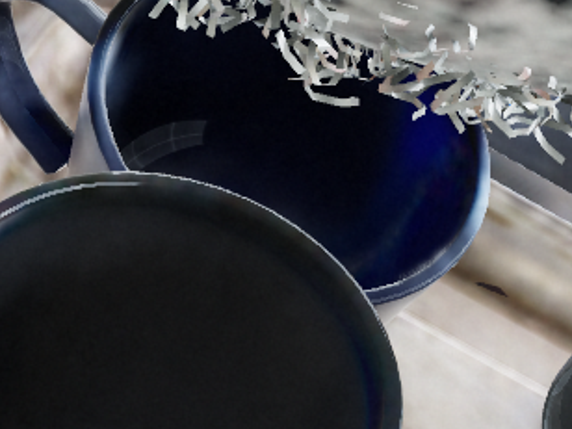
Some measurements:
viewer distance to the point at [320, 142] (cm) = 44.6
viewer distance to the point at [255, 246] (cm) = 34.3
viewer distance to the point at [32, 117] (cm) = 42.4
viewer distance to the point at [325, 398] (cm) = 34.8
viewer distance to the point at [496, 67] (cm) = 12.8
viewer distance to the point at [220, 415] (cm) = 37.4
